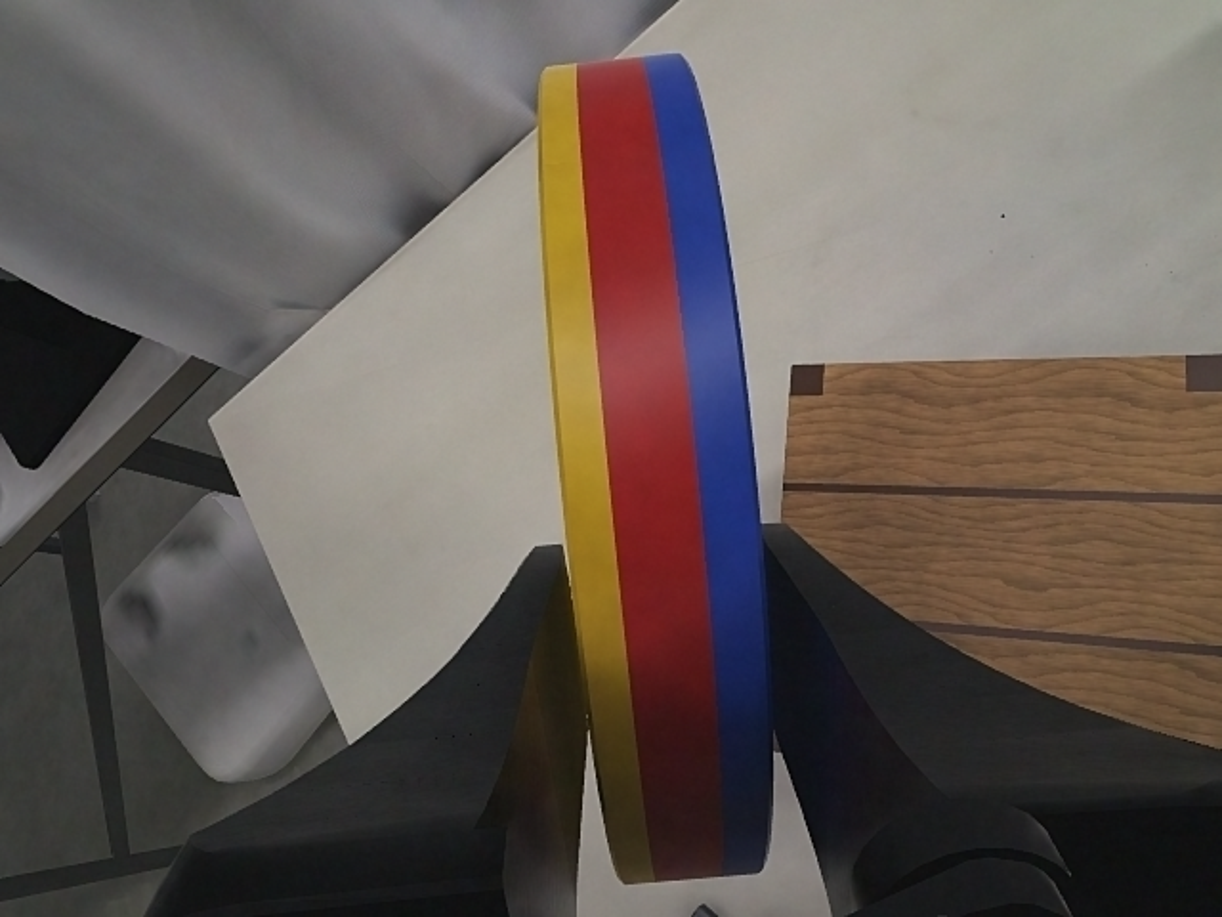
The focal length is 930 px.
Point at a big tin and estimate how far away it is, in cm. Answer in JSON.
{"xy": [667, 511], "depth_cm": 9.5}
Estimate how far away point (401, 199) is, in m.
0.521
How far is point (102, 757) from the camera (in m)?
1.044
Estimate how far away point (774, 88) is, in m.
0.474
